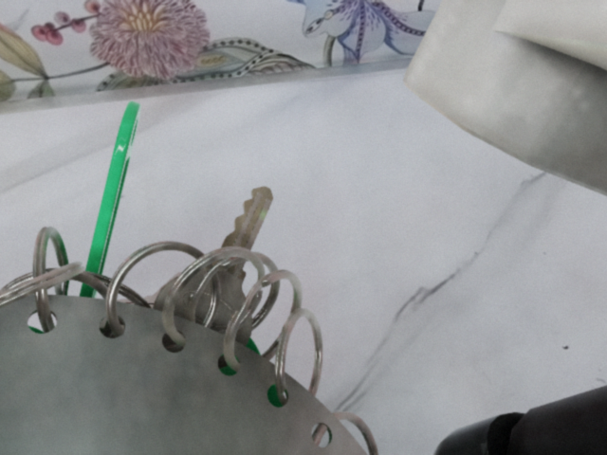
How far back from the lens is the point at (477,419) (meters)? Round it. Digits only.
=> 0.25
Less than 0.2 m from the camera: is that where the green key tag at (101,228) is? (Y/N)
=> Y.
Measured from the camera, is the point at (431,109) farther than the point at (422,281)? (Y/N)
=> Y.
Quick one: the point at (311,417) or the point at (336,12), which is farther out from the camera?
=> point at (336,12)
How far is the point at (285,231) from where the picture was taken (meters)? Round it. Digits only.
=> 0.32
